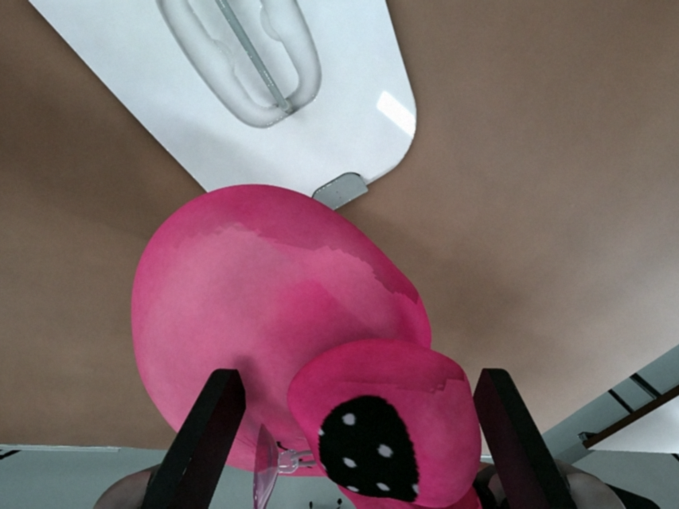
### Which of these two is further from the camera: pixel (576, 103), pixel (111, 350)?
pixel (111, 350)

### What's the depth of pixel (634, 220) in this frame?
41.7 centimeters

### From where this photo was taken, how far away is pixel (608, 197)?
38.2 centimeters

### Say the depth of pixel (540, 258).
43.3 centimeters

